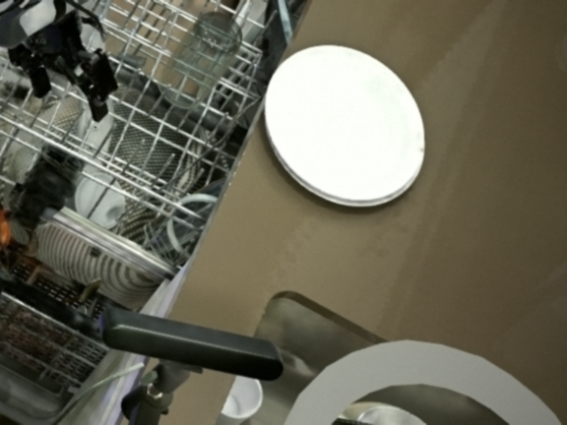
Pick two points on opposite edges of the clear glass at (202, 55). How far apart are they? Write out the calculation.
Actual size: about 13.6 cm
Opposite edges: (171, 103), (229, 16)
Size in pixels = sqrt((229 - 171)^2 + (103 - 16)^2) = 105 px
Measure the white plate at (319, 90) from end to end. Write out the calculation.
Actual size: about 20.0 cm
Opposite edges: (283, 62), (405, 184)
Size in pixels = sqrt((405 - 283)^2 + (184 - 62)^2) = 173 px
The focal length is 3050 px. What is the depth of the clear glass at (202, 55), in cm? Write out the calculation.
Depth = focal length * actual size / size in pixels = 3050 * 13.6 / 105 = 395.0 cm
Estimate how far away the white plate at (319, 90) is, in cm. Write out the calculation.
Depth = focal length * actual size / size in pixels = 3050 * 20.0 / 173 = 352.6 cm
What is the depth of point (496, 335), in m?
3.514
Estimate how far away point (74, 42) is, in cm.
358.4
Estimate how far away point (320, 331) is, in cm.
350.0
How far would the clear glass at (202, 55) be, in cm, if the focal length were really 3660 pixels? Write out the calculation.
Depth = focal length * actual size / size in pixels = 3660 * 13.6 / 105 = 474.1 cm
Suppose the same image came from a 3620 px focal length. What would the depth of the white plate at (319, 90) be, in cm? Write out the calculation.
Depth = focal length * actual size / size in pixels = 3620 * 20.0 / 173 = 418.5 cm
